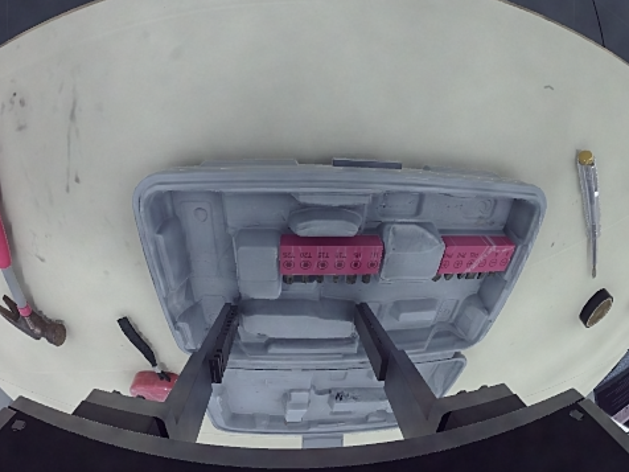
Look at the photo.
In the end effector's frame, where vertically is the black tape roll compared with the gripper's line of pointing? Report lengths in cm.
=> 3.4 cm down
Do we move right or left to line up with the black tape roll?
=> right
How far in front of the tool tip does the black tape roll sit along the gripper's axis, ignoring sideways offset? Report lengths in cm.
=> 1.6 cm
